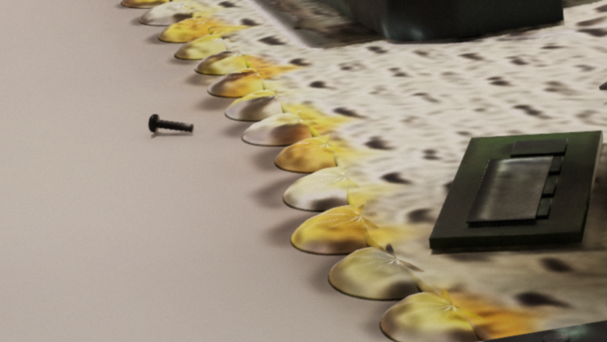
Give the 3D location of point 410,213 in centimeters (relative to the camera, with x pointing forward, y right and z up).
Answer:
(43.0, 2.3, -0.9)

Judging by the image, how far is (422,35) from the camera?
572 millimetres

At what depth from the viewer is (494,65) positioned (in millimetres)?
540

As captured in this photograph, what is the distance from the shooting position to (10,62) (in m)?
0.62

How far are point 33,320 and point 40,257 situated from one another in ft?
0.13

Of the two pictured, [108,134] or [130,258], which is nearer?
[130,258]

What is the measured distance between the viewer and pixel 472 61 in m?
0.55

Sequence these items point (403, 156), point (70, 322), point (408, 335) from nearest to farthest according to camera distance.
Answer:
point (408, 335), point (70, 322), point (403, 156)

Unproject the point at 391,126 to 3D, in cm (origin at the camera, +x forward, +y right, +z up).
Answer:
(49.5, 2.1, 1.1)

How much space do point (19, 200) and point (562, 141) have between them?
0.13 meters

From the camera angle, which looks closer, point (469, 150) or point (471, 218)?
point (471, 218)

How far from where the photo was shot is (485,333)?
0.36 m

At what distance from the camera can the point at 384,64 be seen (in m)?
0.55

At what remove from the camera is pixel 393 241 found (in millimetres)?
414

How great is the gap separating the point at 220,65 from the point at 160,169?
0.09 m

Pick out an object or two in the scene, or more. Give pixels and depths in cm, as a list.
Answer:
- small electronic module (536, 185): 42.3 cm
- small black screw (173, 126): 52.1 cm

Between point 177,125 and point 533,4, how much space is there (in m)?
0.12

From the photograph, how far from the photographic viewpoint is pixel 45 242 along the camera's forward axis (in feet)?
1.48
